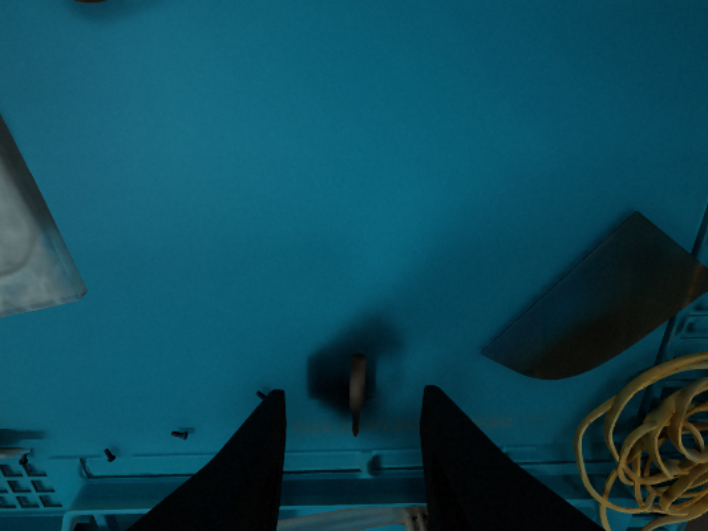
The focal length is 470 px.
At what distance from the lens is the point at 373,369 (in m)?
0.125

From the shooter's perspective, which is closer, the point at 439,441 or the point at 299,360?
the point at 439,441

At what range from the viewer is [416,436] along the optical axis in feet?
0.448

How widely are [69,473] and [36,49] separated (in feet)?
0.397

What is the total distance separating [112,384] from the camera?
12.6 cm

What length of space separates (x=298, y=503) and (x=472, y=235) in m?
0.092

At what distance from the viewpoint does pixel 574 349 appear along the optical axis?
0.120 m

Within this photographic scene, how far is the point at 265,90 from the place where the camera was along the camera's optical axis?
0.092 metres

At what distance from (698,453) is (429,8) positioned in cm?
13.0

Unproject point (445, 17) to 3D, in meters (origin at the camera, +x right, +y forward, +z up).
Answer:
(0.017, 0.087, 0.045)

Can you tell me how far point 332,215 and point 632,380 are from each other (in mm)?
88

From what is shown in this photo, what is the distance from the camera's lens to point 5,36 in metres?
0.087

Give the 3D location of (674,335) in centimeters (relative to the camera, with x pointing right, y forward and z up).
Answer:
(7.9, 11.9, -1.7)

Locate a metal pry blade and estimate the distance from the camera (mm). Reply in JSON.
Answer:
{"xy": [611, 300], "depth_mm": 113}

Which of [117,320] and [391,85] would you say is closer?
[391,85]

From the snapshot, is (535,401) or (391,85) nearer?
(391,85)

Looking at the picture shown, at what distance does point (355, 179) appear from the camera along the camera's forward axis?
0.331ft

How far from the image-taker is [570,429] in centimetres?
13.6

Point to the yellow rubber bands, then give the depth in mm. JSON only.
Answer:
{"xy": [703, 470], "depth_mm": 130}
